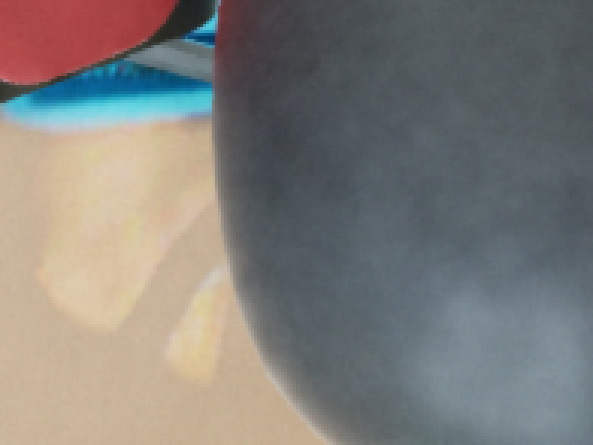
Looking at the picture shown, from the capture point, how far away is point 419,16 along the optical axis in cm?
9.9

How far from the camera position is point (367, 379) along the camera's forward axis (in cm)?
10.0

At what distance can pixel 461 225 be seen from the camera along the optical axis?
94 mm

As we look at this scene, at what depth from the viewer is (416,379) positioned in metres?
0.098

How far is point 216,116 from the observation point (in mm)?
117

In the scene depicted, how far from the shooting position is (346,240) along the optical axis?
0.098 m

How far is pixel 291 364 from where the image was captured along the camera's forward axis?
0.350 feet

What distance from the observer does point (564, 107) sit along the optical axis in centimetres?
9.5
